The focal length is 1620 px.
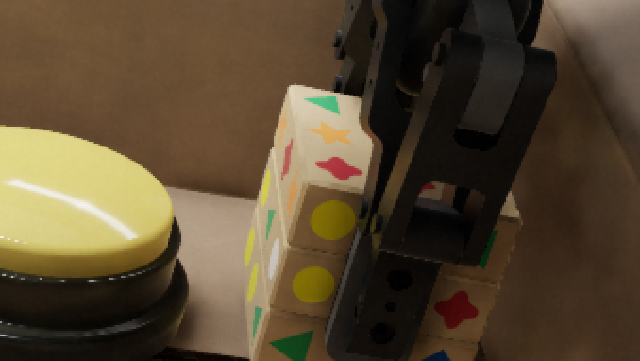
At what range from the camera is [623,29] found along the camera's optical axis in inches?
17.36

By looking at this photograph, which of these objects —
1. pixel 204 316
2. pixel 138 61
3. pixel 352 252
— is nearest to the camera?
pixel 352 252

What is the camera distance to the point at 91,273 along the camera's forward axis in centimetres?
41.1

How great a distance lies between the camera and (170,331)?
1.427 feet

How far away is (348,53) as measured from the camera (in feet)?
1.441

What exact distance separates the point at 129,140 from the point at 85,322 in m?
0.118

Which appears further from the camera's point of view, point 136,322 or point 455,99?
point 136,322

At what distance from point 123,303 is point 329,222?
58mm

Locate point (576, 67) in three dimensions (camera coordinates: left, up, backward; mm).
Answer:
(-70, 31, -439)

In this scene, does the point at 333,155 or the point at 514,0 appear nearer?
the point at 514,0

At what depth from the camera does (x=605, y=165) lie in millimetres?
405

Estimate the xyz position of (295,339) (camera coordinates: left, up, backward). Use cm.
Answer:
(0.6, -4.1, -41.8)

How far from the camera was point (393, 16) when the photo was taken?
0.385 metres

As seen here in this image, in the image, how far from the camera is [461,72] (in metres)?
0.343

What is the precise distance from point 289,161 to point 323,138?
0.42 inches

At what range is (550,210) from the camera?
0.441 m

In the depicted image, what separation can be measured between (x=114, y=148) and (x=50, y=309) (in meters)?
0.122
